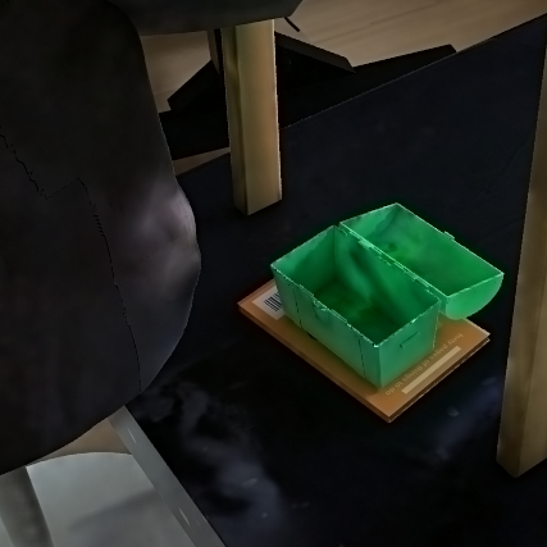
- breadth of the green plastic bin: 0.156 meters
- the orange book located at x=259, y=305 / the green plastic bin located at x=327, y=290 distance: 0.064 meters
